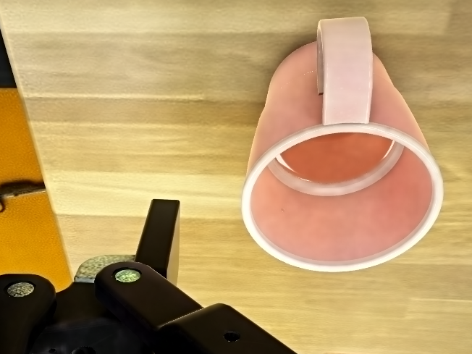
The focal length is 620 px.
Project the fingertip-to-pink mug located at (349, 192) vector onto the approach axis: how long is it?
6.5cm

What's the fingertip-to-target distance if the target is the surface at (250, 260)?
14.7cm

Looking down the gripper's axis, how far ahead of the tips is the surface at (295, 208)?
5.8cm

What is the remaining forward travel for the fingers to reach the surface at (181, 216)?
11.3cm

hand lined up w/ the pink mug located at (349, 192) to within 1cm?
no

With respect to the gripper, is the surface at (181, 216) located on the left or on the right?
left

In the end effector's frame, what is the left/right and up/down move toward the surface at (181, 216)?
5.4cm to the left, 5.4cm down

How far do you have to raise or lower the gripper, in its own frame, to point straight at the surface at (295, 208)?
2.3cm down

